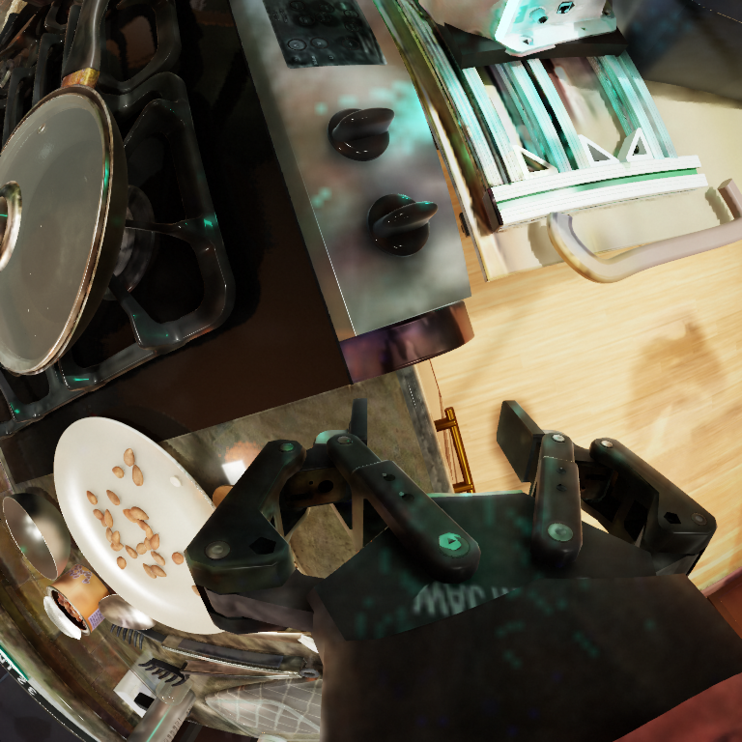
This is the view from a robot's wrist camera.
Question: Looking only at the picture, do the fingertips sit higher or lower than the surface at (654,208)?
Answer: lower

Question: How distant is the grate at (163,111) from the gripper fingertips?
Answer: 26.2 centimeters

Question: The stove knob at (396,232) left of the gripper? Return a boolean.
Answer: true

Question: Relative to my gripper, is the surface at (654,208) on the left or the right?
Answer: right

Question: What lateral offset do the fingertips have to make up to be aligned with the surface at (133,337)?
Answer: left 22.8 centimeters

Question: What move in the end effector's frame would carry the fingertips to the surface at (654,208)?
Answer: right 29.3 centimeters, up 15.3 centimeters, forward 19.3 centimeters

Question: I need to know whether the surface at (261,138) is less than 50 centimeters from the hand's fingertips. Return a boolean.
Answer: true

